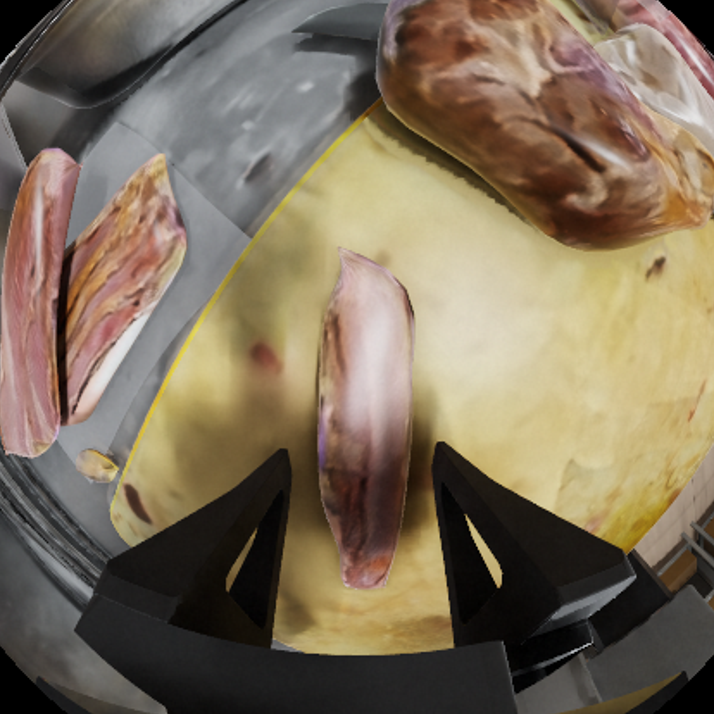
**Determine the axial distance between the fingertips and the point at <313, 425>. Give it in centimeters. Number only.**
1.3

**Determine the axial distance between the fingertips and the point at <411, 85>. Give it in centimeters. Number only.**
1.1

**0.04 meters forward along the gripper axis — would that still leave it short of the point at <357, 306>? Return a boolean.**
False

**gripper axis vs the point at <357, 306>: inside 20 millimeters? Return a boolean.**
False

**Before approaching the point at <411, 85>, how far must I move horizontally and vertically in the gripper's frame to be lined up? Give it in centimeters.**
1.4 to the right, 12.2 up

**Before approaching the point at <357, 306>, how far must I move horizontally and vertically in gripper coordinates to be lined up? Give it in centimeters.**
0.1 to the left, 5.2 up

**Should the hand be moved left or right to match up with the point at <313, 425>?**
left

